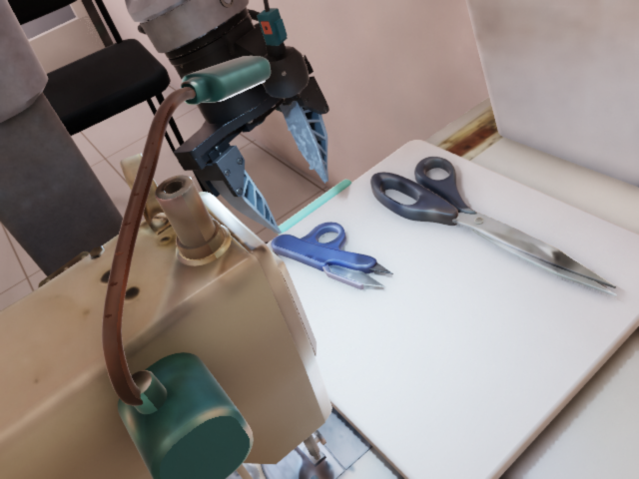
Could you tell me how far apart the black chair seen at (101, 79) and the hollow cylinder seen at (172, 201) really are? Round it.
It's about 166 cm.
Please identify which of the hollow cylinder seen at (172, 201) and the blue thread snips seen at (324, 257) is nearest the camera.
The nearer one is the hollow cylinder.
What's the distance to the green gooseneck lamp seen at (202, 426) from the camera position? Round it.
The green gooseneck lamp seen at (202, 426) sits about 20 cm away.
For this image, determine the depth of the black chair seen at (101, 79). Round it.
That's 169 cm.
